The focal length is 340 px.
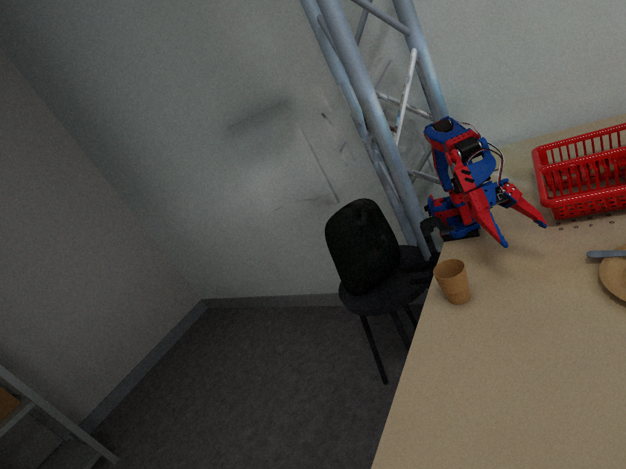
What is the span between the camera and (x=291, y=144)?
60.19 inches

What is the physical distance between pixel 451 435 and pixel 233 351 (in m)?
1.930

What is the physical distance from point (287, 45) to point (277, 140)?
1.298 ft

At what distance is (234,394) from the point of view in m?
1.821

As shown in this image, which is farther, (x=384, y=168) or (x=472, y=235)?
(x=384, y=168)

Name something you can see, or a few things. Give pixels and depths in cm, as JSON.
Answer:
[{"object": "light brown cup", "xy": [447, 281], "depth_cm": 56.0}]

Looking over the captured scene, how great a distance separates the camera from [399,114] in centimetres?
95.8

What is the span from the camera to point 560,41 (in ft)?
2.950

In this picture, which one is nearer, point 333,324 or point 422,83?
point 422,83

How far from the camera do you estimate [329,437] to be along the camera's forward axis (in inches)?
52.80

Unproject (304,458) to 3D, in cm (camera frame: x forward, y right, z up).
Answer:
(132.1, -3.1, -86.1)

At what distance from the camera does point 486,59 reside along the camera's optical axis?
3.297 feet

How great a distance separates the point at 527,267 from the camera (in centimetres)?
58.3

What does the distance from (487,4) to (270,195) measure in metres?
1.185

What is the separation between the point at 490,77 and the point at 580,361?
0.913 meters

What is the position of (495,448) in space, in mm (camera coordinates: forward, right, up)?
(381, 210, -247)

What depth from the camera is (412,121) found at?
1.217m

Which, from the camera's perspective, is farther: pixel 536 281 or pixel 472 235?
pixel 472 235
